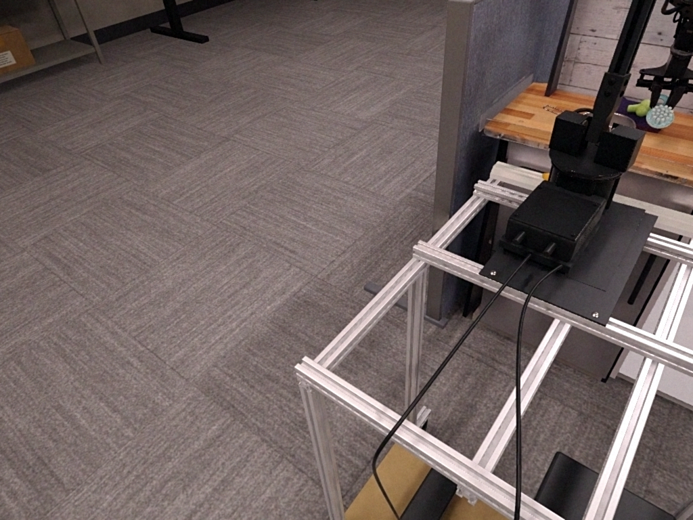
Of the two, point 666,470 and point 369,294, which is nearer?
point 666,470

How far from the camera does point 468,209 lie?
78.9 cm

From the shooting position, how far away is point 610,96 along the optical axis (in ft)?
1.950

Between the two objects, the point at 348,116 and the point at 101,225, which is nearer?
the point at 101,225

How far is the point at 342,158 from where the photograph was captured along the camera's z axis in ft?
6.848

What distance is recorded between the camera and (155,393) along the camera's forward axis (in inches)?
48.78

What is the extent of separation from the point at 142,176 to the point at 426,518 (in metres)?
1.824

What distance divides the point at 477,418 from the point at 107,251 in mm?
1371

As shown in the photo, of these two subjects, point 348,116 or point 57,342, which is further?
point 348,116

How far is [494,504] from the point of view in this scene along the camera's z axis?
43.1cm

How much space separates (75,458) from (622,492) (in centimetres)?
113.7

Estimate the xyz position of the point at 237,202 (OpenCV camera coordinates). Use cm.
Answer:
(-43.8, -23.2, 188.5)

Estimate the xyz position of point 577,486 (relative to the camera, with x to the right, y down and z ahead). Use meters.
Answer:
(0.326, 0.320, 0.665)

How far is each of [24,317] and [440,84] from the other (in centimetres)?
224.6

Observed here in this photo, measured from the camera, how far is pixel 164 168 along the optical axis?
2.123 m

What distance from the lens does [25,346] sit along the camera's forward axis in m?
1.390

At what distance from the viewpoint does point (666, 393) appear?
3.636 ft
